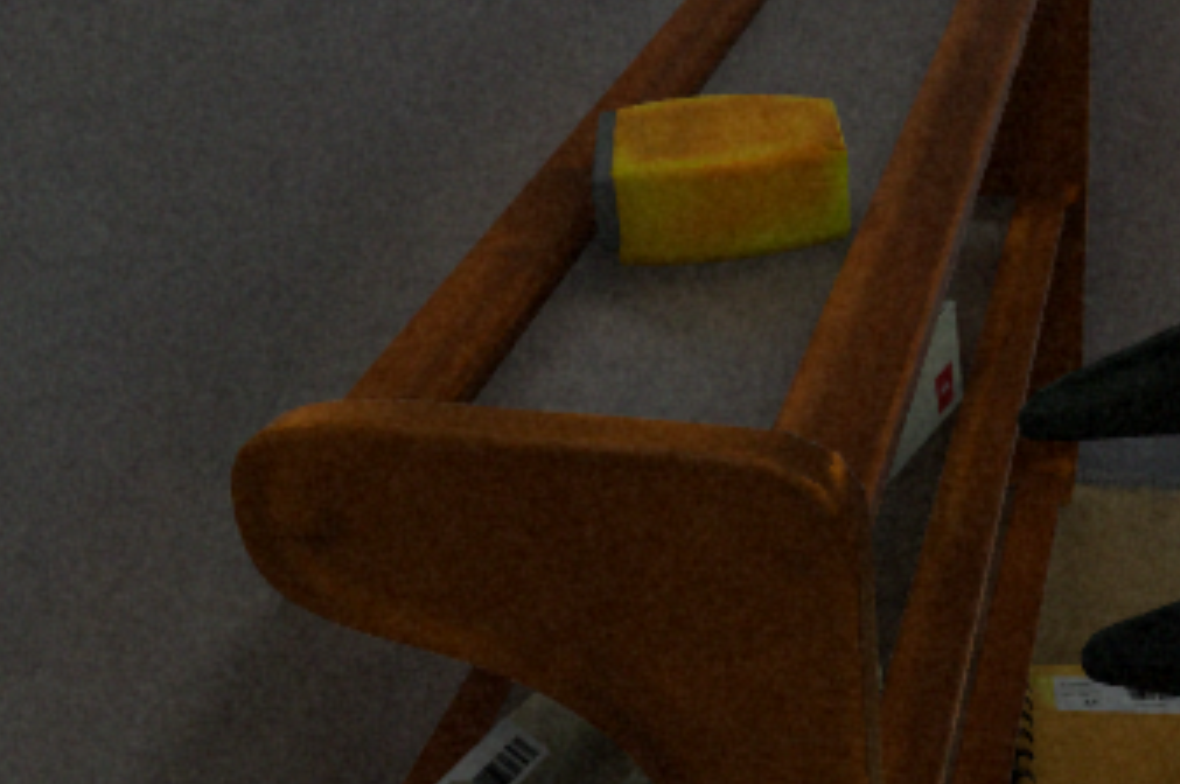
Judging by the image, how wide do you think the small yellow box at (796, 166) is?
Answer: Close to 0.05 meters.
